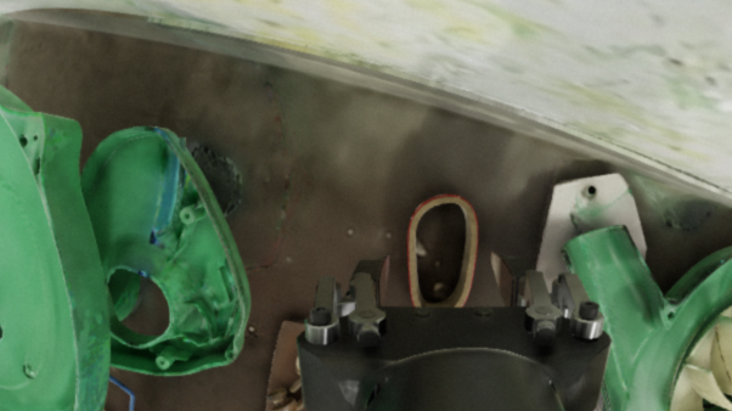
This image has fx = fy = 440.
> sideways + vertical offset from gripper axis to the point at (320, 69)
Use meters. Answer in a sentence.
Move 0.067 meters left and 0.102 meters up to align with the point at (320, 69).
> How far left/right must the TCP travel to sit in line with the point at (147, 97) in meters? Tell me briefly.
0.200 meters left, roughly.
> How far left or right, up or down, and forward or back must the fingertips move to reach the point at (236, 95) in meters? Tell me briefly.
0.129 meters left, 0.091 meters up and 0.040 meters forward, gripper frame.
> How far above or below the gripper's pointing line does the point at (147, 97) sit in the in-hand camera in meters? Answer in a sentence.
The point at (147, 97) is 0.094 meters up.
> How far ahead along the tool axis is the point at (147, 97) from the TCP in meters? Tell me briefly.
0.040 meters from the fingertips.
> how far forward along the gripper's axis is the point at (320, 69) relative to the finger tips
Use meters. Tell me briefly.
The point at (320, 69): 0.014 meters.
